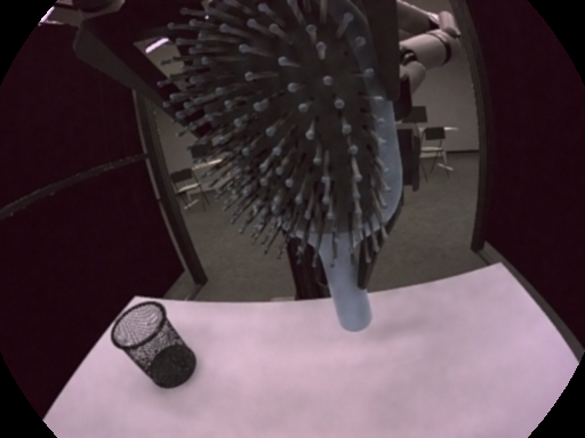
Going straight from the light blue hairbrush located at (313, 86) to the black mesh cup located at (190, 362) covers 33.5 centimeters.
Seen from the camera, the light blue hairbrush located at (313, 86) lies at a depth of 5.5 centimeters.
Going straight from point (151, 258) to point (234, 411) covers 142.0 centimeters.
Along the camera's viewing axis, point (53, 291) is 54.9 centimeters out.
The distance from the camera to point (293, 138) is 6.8 centimeters.
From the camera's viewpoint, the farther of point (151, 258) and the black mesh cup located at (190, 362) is point (151, 258).
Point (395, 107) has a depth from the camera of 18.2 centimeters.
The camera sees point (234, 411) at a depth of 18.3 centimeters.
